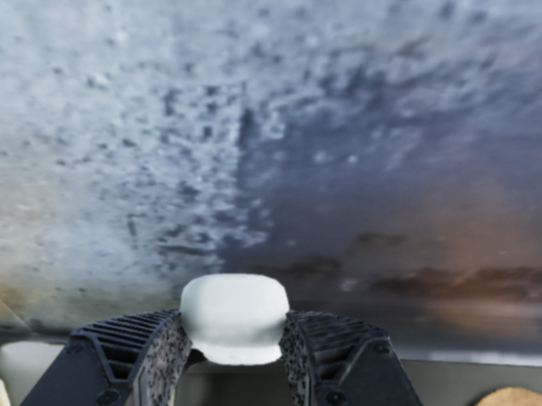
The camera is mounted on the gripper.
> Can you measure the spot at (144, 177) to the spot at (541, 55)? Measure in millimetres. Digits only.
179
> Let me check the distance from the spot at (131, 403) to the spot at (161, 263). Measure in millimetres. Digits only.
200
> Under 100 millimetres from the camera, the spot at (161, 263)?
No.
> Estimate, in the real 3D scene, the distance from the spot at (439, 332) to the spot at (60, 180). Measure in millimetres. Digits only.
355
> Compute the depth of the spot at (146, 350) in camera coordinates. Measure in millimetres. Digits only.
117
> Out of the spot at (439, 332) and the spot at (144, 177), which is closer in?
spot at (144, 177)
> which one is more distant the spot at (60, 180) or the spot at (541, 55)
spot at (60, 180)
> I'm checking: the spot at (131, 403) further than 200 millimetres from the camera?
No.
